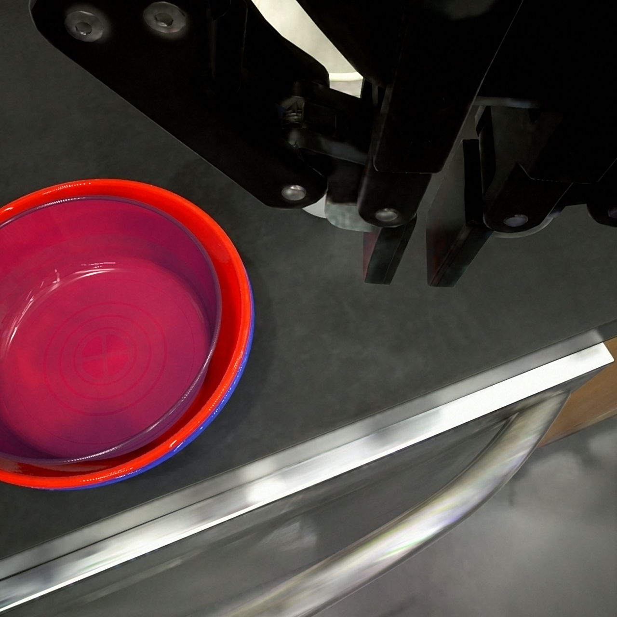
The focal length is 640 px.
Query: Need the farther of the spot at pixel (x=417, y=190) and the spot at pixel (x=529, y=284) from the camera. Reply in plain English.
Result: Looks like the spot at pixel (x=529, y=284).
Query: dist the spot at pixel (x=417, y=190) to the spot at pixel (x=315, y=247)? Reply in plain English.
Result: The distance is about 8.9 inches.
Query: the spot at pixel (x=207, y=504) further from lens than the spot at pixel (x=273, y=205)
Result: yes
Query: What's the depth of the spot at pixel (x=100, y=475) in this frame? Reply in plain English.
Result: Depth: 9.3 inches.
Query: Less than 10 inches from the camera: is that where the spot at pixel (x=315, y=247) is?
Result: no
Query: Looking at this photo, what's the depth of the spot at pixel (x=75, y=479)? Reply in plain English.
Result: 9.3 inches, roughly.
